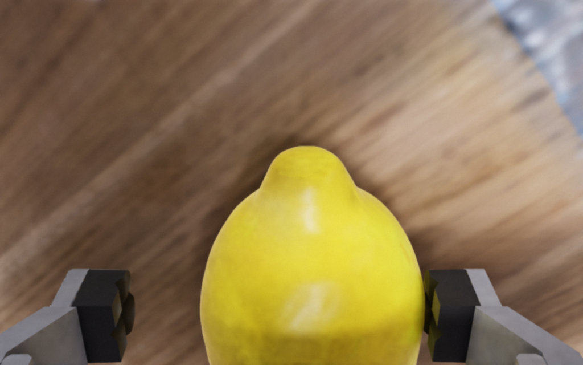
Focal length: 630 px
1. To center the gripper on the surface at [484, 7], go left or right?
Right
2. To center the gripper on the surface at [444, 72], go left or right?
Right
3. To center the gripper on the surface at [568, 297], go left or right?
Right
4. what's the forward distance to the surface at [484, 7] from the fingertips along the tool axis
2.8 centimeters
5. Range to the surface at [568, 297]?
20.2 centimeters
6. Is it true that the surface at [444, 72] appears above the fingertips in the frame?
Yes
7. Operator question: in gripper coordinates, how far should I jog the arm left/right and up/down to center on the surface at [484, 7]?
Right: 5.3 centimeters, then up: 6.7 centimeters
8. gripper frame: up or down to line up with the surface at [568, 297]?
Down
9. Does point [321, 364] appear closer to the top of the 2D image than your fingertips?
No
